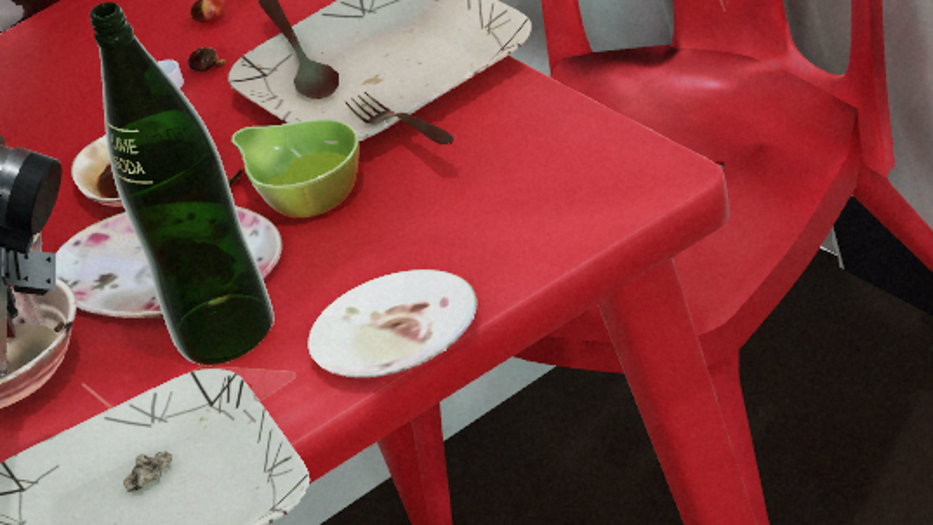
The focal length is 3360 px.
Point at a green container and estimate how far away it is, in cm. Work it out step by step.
Position in the image: (294, 160)
Edges: (247, 175), (357, 162)
Span in pixels = sqrt((357 - 247)^2 + (175 - 162)^2) = 111 px
True span ≈ 8.8 cm
Depth = focal length * true span / span in pixels = 3360 * 8.8 / 111 = 266.4 cm
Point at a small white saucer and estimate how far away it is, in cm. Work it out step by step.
Position in the image: (414, 313)
Edges: (309, 351), (476, 296)
Span in pixels = sqrt((476 - 309)^2 + (351 - 296)^2) = 176 px
True span ≈ 12.7 cm
Depth = focal length * true span / span in pixels = 3360 * 12.7 / 176 = 242.5 cm
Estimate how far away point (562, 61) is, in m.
3.254
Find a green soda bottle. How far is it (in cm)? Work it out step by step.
Position in the image: (162, 167)
Edges: (108, 1), (234, 359)
Span in pixels = sqrt((234 - 108)^2 + (359 - 1)^2) = 380 px
True span ≈ 28.6 cm
Depth = focal length * true span / span in pixels = 3360 * 28.6 / 380 = 252.9 cm
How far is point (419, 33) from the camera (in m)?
2.783
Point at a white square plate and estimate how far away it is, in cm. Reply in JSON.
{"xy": [202, 419], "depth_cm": 240.7}
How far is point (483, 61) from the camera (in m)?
2.711
